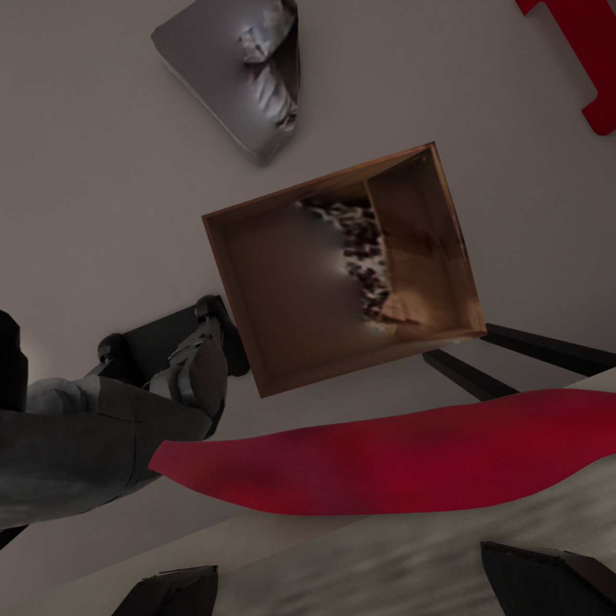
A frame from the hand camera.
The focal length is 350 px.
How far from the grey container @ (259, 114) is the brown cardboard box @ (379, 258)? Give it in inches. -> 15.3
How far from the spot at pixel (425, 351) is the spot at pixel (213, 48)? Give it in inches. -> 28.1
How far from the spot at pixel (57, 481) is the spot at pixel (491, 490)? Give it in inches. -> 9.8
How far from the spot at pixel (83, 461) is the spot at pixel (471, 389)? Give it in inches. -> 21.6
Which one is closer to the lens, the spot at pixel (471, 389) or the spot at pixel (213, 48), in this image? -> spot at pixel (471, 389)
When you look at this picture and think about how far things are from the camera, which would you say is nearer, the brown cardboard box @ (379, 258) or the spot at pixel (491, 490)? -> spot at pixel (491, 490)
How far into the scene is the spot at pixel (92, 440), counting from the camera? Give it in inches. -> 9.5
